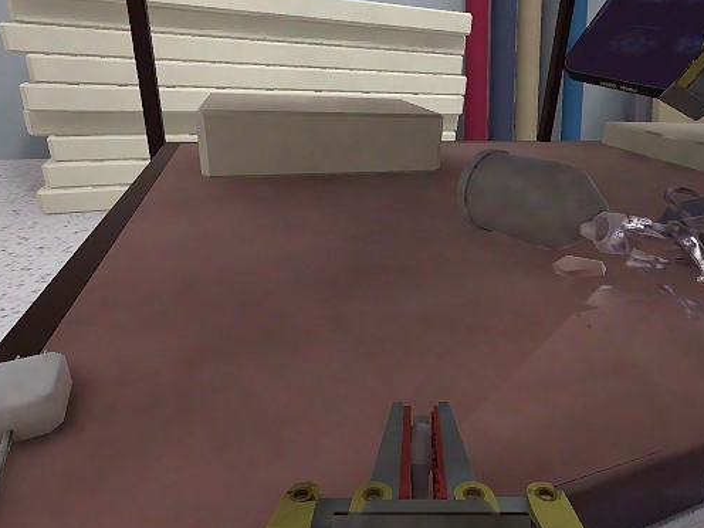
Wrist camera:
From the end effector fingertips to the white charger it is 19.7 centimetres.
